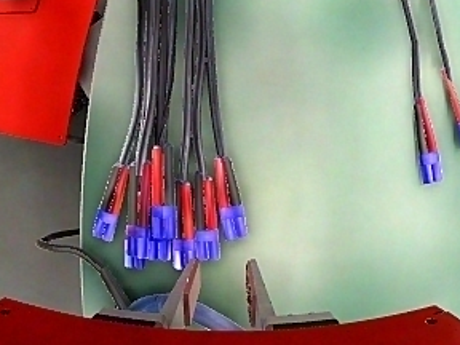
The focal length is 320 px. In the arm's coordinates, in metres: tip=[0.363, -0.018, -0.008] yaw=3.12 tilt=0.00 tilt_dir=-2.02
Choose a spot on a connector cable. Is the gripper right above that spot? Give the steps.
Connector cable: pixel (136, 237)
Where the gripper would land: (224, 255)
Error right in the picture ≈ -0.063 m
Error up in the picture ≈ 0.018 m
Picture right, in the arm's axes = (cos(yaw), sin(yaw)) = (cos(3.12), sin(3.12)) = (-1.000, 0.022)
Picture up, in the arm's axes = (-sin(yaw), cos(yaw)) = (-0.022, -1.000)
Move = error right × picture right + error up × picture up = -0.063 × (-1.000, 0.022) + 0.018 × (-0.022, -1.000) = (0.063, -0.019) m
Goal = tip + move = (0.363, -0.018) + (0.063, -0.019) = (0.426, -0.037) m
Distance to move = √(0.063² + (-0.019)²) = 0.066 m
Lined up (within 0.02 m)? 0.066 ≥ 0.02, so no
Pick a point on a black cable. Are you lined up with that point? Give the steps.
Black cable: pixel (414, 42)
Where the gripper would land: (224, 255)
Error right in the picture ≈ 0.168 m
Error up in the picture ≈ 0.175 m
Picture right, in the arm's axes = (cos(yaw), sin(yaw)) = (cos(3.12), sin(3.12)) = (-1.000, 0.022)
Picture up, in the arm's axes = (-sin(yaw), cos(yaw)) = (-0.022, -1.000)
Move = error right × picture right + error up × picture up = 0.168 × (-1.000, 0.022) + 0.175 × (-0.022, -1.000) = (-0.172, -0.171) m
Goal = tip + move = (0.363, -0.018) + (-0.172, -0.171) = (0.191, -0.189) m
Distance to move = √((-0.172)² + (-0.171)²) = 0.243 m
Lined up (within 0.02 m)? 0.243 ≥ 0.02, so no
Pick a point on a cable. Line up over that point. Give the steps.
Cable: pixel (187, 79)
Where the gripper would land: (224, 255)
Error right in the picture ≈ -0.028 m
Error up in the picture ≈ 0.135 m
Picture right, in the arm's axes = (cos(yaw), sin(yaw)) = (cos(3.12), sin(3.12)) = (-1.000, 0.022)
Picture up, in the arm's axes = (-sin(yaw), cos(yaw)) = (-0.022, -1.000)
Move = error right × picture right + error up × picture up = -0.028 × (-1.000, 0.022) + 0.135 × (-0.022, -1.000) = (0.025, -0.136) m
Goal = tip + move = (0.363, -0.018) + (0.025, -0.136) = (0.388, -0.154) m
Distance to move = √(0.025² + (-0.136)²) = 0.138 m
Already lined up (within 0.02 m)? 0.138 ≥ 0.02, so no
